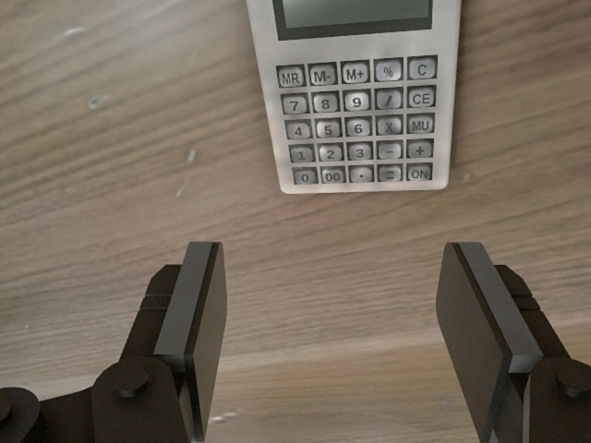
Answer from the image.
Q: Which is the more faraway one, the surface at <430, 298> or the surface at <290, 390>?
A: The surface at <290, 390>.
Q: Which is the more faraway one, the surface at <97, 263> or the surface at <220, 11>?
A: The surface at <97, 263>.
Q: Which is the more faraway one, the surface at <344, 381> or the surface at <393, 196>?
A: The surface at <344, 381>.
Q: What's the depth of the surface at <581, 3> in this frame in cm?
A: Roughly 14.5 cm.
